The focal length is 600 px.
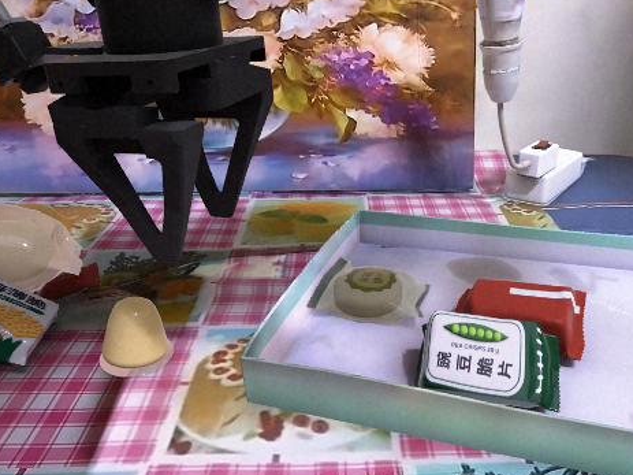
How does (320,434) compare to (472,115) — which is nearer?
(320,434)

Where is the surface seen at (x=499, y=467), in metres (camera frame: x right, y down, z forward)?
(0.090, 0.112, 0.290)

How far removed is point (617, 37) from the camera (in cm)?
73.0

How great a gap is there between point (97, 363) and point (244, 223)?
0.759 ft

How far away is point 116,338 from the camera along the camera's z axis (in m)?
0.369

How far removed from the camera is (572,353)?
0.352 m

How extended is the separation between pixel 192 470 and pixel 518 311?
206 mm

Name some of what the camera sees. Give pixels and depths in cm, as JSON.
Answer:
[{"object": "green snack pack", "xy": [499, 373], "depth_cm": 31.5}, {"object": "pale green cookie pack", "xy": [341, 293], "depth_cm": 41.0}, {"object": "white power strip", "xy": [544, 158], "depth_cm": 58.4}, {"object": "yellow jelly cup", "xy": [137, 351], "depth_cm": 37.0}]

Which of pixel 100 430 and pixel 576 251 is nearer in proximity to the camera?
pixel 100 430

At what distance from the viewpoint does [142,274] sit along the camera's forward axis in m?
0.497

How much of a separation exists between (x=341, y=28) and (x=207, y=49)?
391mm

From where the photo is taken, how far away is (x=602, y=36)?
2.394 feet

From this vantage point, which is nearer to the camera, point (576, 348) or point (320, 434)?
point (320, 434)

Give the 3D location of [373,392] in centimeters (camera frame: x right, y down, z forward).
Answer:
(3.0, 7.9, 30.6)

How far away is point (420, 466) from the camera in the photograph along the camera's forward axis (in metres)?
0.294

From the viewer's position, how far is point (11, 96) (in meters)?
0.665

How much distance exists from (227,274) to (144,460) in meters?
0.202

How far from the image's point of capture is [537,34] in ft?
2.402
